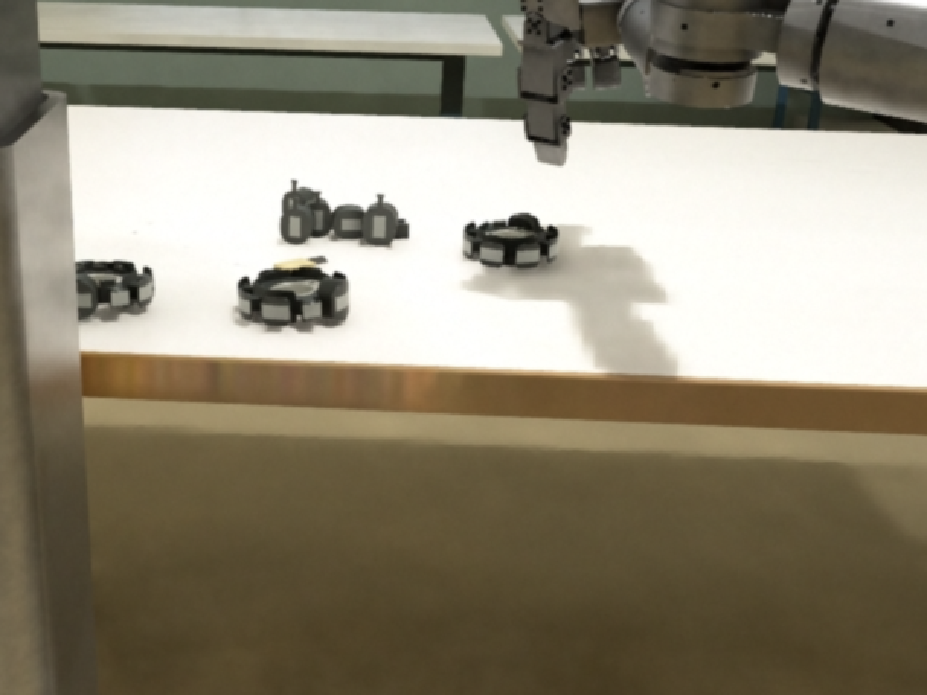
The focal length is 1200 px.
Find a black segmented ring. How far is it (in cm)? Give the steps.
Location: (323, 296)
Edge pixels: (237, 299), (349, 293)
Apparent size = √((349 − 237)² + (299 − 293)²) = 112 px
Physical size ≈ 8.2 cm
Depth = focal length × physical size / apparent size = 1200 × 8.2 / 112 = 87.9 cm
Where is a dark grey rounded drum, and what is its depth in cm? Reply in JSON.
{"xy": [299, 215], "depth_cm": 107.9}
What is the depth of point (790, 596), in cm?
209.1
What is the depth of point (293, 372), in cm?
81.6
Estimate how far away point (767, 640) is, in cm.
196.3
